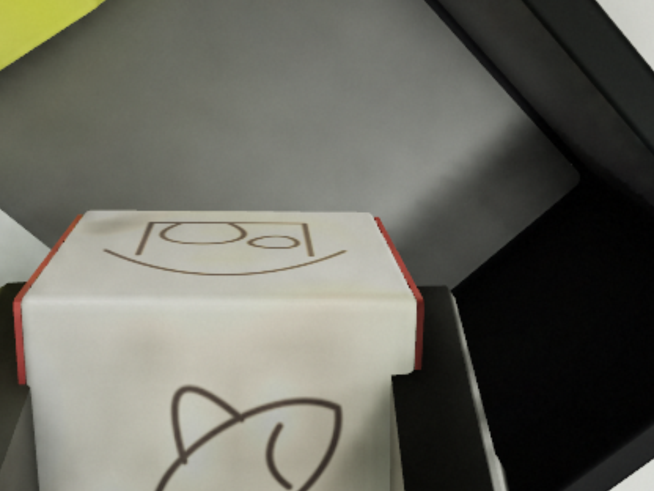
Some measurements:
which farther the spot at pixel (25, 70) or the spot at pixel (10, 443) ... the spot at pixel (25, 70)
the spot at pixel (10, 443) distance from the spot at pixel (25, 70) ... 11.2 centimeters
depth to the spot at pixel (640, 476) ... 20.9 centimeters
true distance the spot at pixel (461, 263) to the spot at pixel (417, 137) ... 2.6 centimeters
